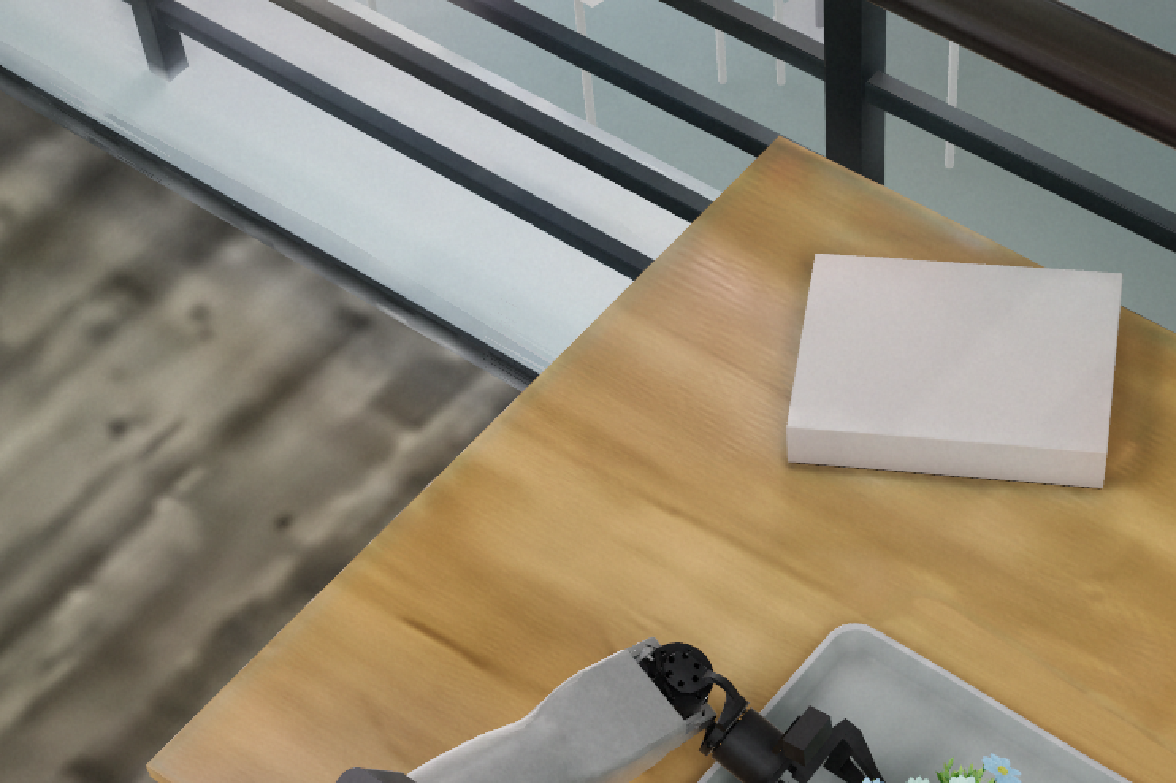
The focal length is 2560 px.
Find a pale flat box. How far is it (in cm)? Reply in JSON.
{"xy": [980, 349], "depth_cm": 260.3}
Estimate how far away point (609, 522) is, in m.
2.547
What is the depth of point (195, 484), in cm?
357.8
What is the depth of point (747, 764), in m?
2.246
